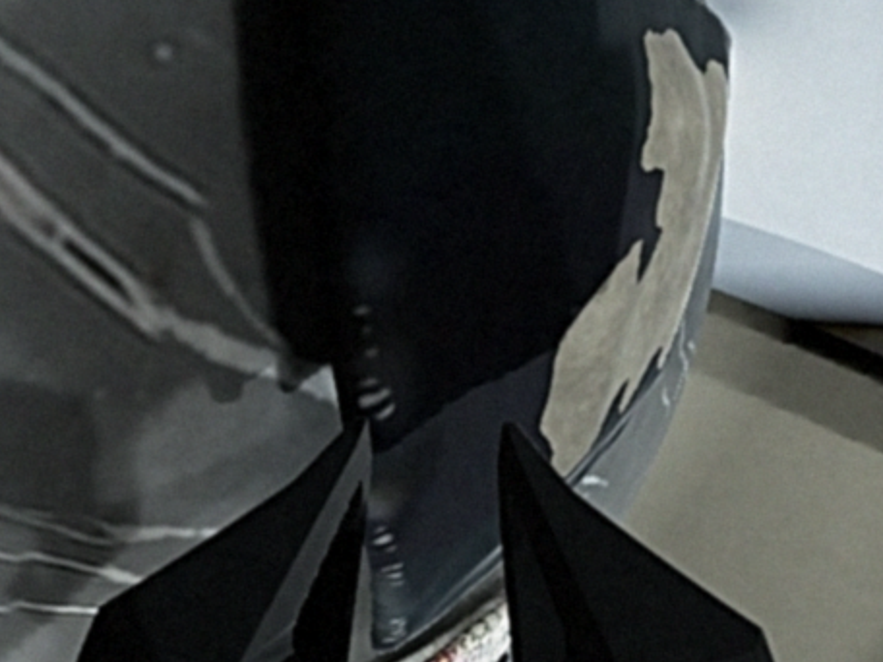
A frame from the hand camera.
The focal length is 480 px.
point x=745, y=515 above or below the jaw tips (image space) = below
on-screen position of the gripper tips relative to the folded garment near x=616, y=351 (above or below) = below
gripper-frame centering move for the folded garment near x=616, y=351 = right: 0.061 meters, down: 0.011 meters
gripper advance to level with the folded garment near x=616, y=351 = 0.050 meters
